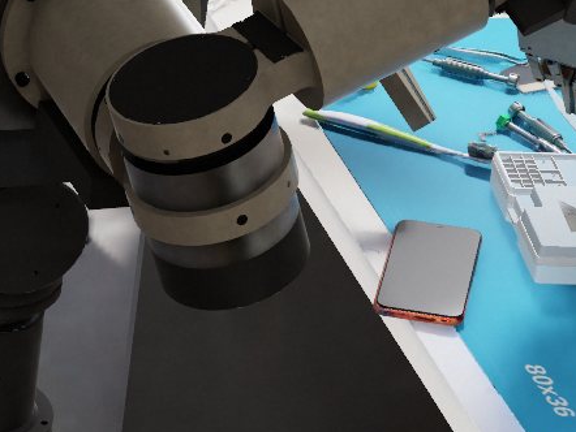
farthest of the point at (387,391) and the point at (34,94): The point at (387,391)
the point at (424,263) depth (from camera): 2.84 m
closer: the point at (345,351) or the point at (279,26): The point at (279,26)
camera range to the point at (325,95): 2.29 m
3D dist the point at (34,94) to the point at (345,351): 1.37 m
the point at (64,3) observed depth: 2.45 m
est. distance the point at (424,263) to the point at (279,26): 0.57 m
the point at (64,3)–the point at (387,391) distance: 1.51 m
